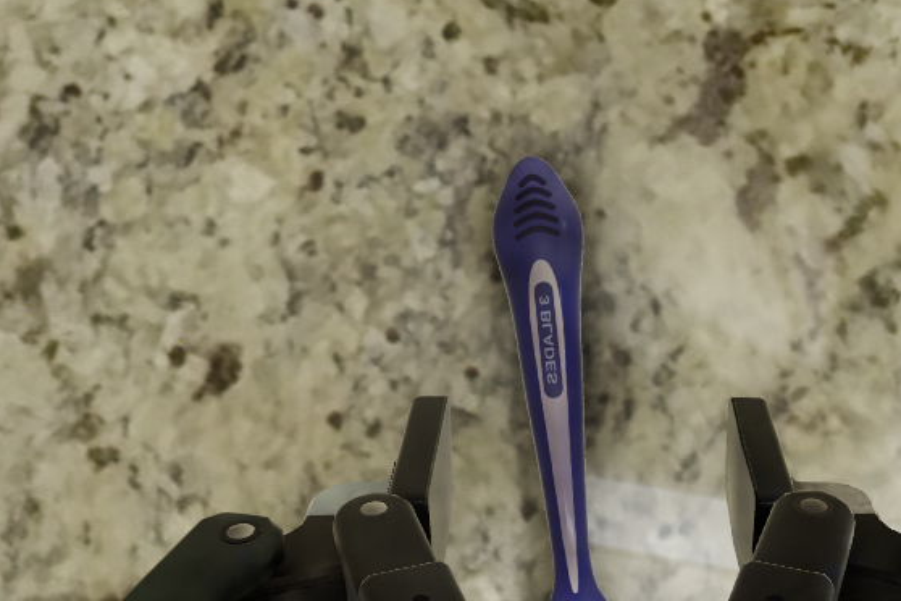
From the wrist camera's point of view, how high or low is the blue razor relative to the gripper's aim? In the gripper frame, the vertical correction needed to align with the blue razor is 24 mm up.
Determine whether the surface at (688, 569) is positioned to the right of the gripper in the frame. yes
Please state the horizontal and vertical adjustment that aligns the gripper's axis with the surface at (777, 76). Aligning the claw with the surface at (777, 76) in the end effector's frame takes 46 mm right and 54 mm up.
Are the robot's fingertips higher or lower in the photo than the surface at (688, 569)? The robot's fingertips are higher in the photo.
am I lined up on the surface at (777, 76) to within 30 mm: no
